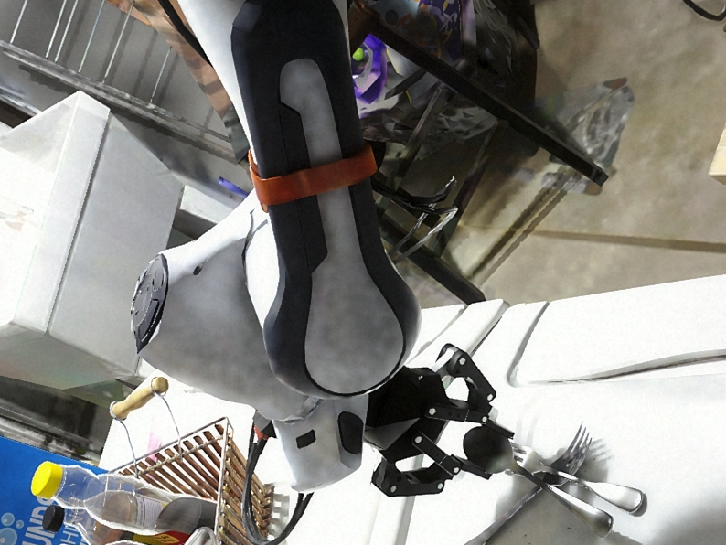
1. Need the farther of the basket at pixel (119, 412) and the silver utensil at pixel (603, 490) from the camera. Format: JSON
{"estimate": "basket"}
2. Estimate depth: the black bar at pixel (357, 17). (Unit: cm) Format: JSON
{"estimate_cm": 195.8}
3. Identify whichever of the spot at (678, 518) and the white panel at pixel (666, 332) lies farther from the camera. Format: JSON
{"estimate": "white panel at pixel (666, 332)"}
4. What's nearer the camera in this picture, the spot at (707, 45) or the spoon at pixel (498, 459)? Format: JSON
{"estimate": "spoon at pixel (498, 459)"}
